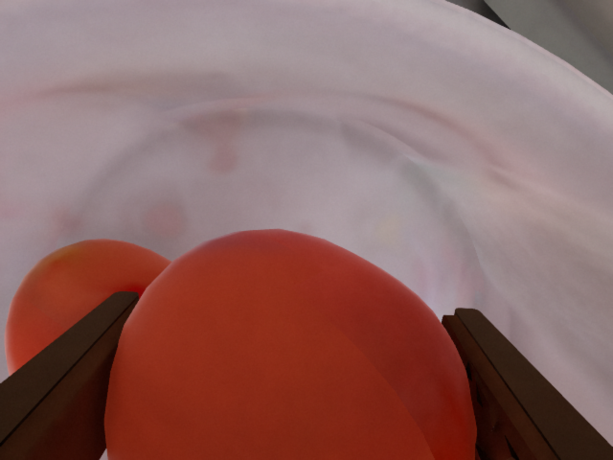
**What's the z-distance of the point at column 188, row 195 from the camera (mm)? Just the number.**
122

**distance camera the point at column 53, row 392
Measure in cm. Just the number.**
4.1

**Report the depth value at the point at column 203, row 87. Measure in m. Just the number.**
0.082

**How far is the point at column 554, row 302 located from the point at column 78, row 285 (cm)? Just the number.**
11.7

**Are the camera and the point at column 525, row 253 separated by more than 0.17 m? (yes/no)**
no

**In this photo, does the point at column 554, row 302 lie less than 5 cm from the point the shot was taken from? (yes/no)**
no

